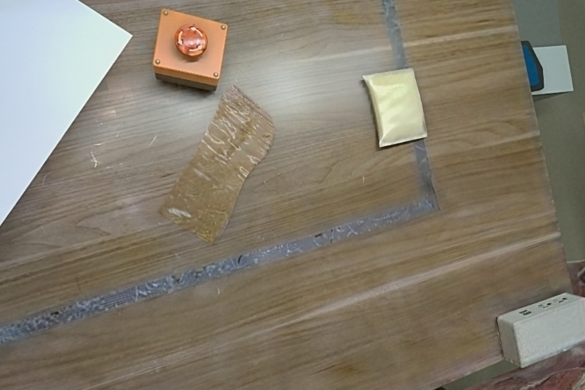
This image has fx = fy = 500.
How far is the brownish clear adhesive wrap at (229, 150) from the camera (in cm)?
66.3
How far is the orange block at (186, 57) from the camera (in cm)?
62.9
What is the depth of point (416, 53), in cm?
75.0
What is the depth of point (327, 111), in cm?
70.6
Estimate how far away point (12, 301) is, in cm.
58.6
